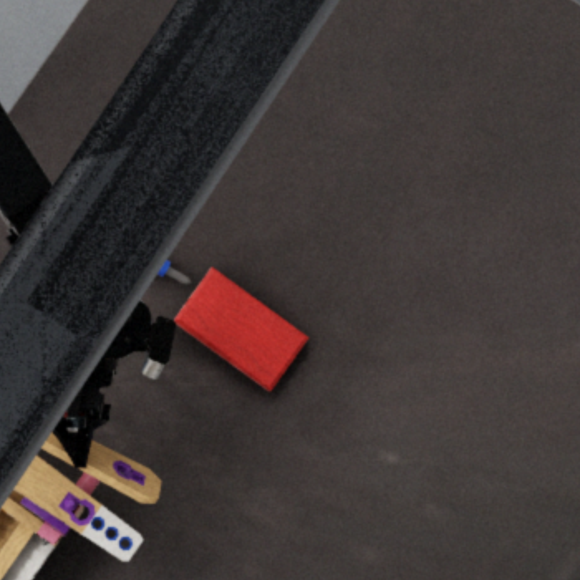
Find out if the red rectangular block at (x=227, y=307) is farther than 2 m from the camera
Reply YES or NO.
YES

What's the distance to the surface at (x=353, y=252) from the camera position in m?
4.67 m

How far off is the surface at (x=207, y=338) from whoever took this picture in m?
4.62 m

8.2 m — is the surface at (x=343, y=194) closer than that to the camera? Reply YES or NO.
YES

